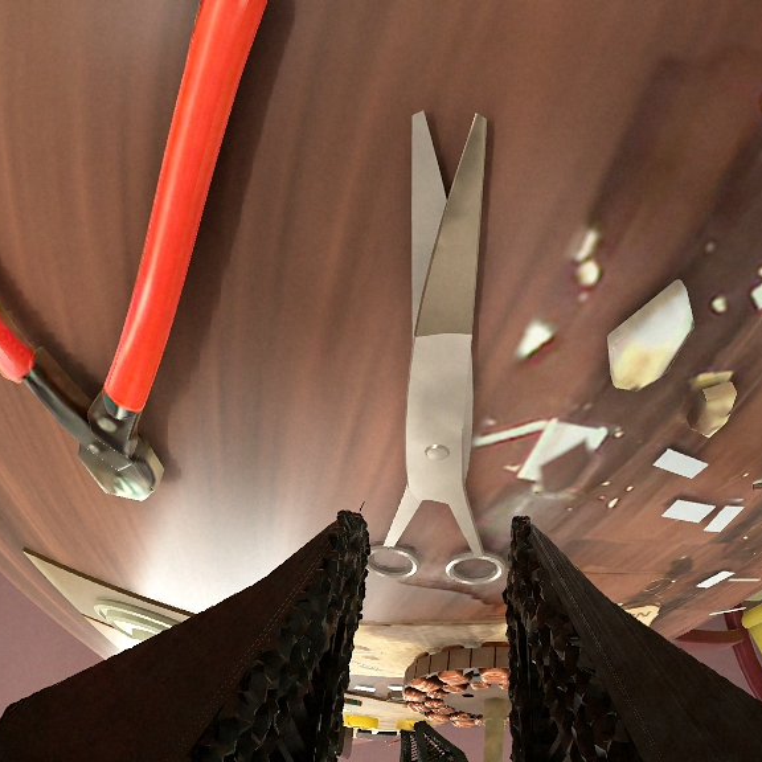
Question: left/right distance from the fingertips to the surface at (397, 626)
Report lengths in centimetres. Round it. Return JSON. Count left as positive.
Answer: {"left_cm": 3}

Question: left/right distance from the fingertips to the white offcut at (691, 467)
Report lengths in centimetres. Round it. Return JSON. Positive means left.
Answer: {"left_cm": -8}

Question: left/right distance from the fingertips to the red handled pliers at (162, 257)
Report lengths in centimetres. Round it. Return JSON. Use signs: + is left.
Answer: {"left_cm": 6}

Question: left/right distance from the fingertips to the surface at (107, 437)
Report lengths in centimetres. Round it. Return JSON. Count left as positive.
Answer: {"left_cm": 11}

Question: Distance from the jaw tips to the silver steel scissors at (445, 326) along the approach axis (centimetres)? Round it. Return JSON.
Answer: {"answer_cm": 3}

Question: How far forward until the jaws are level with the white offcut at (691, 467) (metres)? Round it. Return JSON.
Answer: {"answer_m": 0.05}

